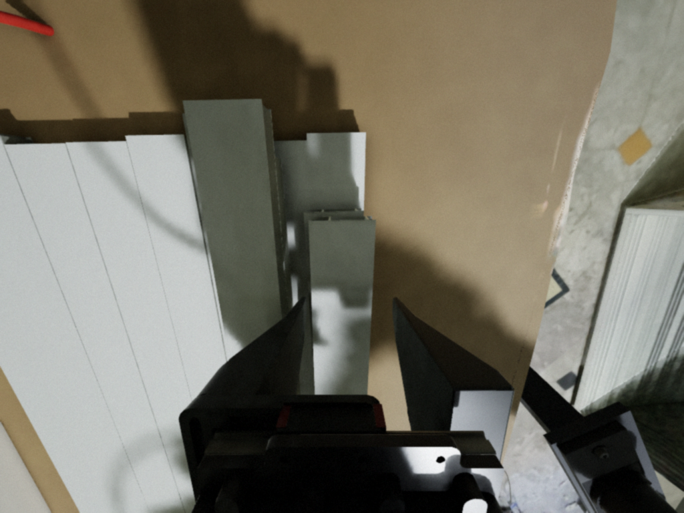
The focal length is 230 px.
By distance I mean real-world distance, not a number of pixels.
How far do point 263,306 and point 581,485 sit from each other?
46.8cm

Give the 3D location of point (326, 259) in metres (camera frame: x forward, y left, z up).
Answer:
(0.152, 0.010, -0.002)

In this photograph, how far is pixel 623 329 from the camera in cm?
119.9

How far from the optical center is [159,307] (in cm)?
20.1

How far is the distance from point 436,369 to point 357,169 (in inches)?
5.44

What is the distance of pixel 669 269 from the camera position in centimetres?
110.1

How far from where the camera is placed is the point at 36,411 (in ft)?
0.766

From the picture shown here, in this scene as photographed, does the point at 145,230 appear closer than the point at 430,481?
No

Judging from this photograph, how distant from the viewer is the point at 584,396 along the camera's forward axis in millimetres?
1332

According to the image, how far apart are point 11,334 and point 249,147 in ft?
0.942

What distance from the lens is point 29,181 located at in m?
0.169

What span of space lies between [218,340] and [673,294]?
78.45 inches

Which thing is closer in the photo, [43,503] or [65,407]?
[65,407]

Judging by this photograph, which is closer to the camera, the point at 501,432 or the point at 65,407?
the point at 501,432

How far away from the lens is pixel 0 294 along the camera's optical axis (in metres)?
0.195

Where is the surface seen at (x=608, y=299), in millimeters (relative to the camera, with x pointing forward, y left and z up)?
(1148, -1326, -215)

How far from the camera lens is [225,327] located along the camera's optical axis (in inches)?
6.51

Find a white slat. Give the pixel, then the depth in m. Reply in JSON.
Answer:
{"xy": [95, 178], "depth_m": 0.170}
